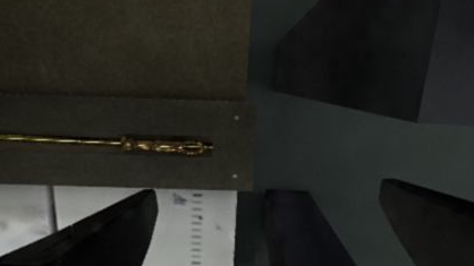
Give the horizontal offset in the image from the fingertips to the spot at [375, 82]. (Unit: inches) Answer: 3.9 right
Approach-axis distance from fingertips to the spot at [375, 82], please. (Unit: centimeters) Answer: 13.7
